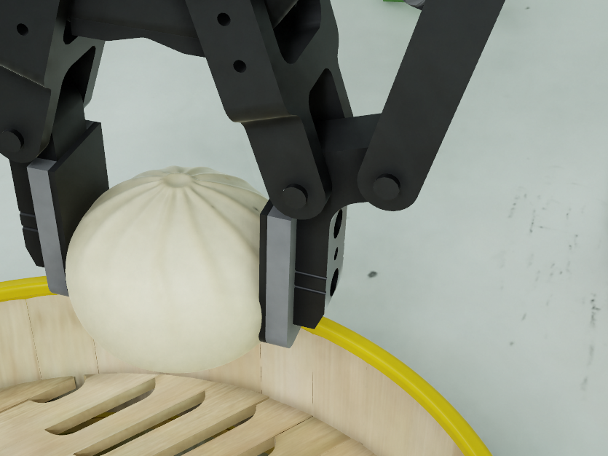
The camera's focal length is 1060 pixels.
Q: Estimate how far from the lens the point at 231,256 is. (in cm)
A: about 22.4 centimeters
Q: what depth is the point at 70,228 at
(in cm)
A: about 23.7 centimeters
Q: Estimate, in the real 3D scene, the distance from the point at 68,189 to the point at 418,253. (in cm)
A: about 21.9 centimeters
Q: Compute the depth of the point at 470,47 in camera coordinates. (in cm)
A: about 17.8 centimeters
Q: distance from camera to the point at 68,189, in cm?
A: about 23.2 centimeters
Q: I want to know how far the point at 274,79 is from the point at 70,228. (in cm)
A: about 7.3 centimeters
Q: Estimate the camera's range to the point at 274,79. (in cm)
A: about 18.8 centimeters
